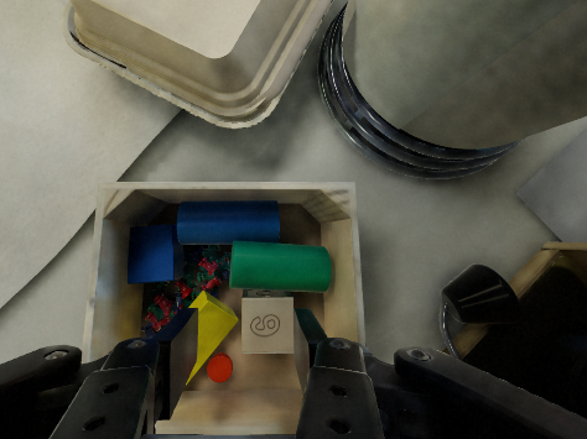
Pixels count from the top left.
Q1. How far away does the metal paper towel holder located at (479, 158) sit from the point where this was shot in cm? Round it. Say it as you would aloud.
A1. Nineteen centimetres

Q2. I'm wondering whether the green toy block located at (306, 264) is less wide than 5.3 centimetres. (yes/no)
A2. Yes

Q3. Can you estimate how wide the blue cylinder located at (224, 217) actually is in cm? Round it. Say it as you would aloud.
A3. Three centimetres

Q4. Camera distance of the blue cylinder located at (224, 217) in cm? Round it. Say it as you would aloud.
A4. Seventeen centimetres

